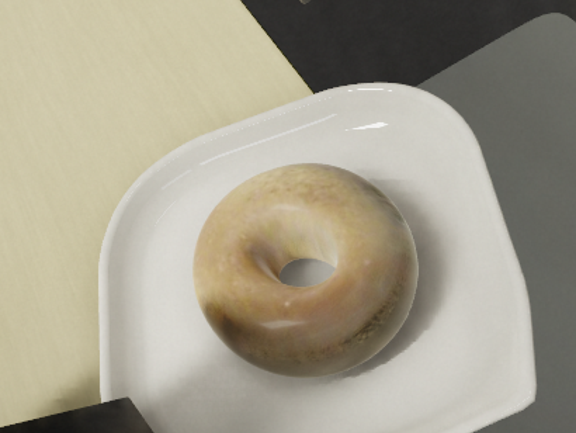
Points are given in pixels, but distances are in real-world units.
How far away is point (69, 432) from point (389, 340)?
4.13 inches

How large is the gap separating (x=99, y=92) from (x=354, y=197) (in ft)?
0.593

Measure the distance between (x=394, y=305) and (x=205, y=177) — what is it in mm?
111

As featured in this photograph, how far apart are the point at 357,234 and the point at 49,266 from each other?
0.506 feet

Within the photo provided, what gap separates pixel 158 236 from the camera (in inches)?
13.67

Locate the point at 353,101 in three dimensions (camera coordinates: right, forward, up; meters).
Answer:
(0.024, 0.339, 0.043)

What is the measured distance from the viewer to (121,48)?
434mm

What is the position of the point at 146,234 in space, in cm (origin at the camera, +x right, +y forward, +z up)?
(-5.6, 34.8, -0.7)

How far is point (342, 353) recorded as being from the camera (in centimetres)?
27.3

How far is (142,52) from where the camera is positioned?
42.7cm

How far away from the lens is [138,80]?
417mm

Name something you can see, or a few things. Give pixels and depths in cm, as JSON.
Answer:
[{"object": "brown donut", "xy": [330, 225], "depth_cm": 28.9}]

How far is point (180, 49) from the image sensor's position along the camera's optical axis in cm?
41.9

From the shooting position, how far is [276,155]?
0.348 m

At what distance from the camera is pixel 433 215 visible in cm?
31.0
